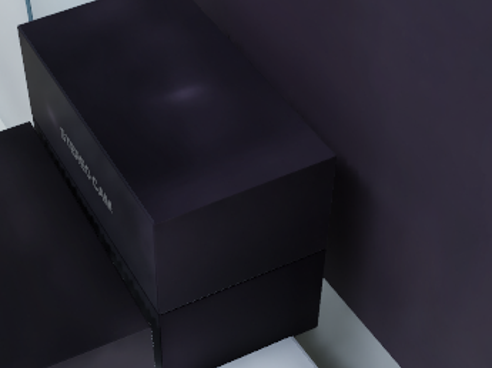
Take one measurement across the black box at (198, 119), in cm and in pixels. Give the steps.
Real span ≈ 13.0 cm
Edges: (82, 193), (265, 77)
Apparent span = √((265 - 82)² + (193 - 77)²) = 217 px
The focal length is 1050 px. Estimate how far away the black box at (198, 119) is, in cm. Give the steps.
Depth = focal length × real span / apparent span = 1050 × 13.0 / 217 = 62.9 cm
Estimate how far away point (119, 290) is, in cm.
60.6
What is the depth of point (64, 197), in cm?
66.1
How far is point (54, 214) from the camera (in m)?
0.65
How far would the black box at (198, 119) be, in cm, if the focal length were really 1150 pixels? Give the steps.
Depth = focal length × real span / apparent span = 1150 × 13.0 / 217 = 68.9 cm
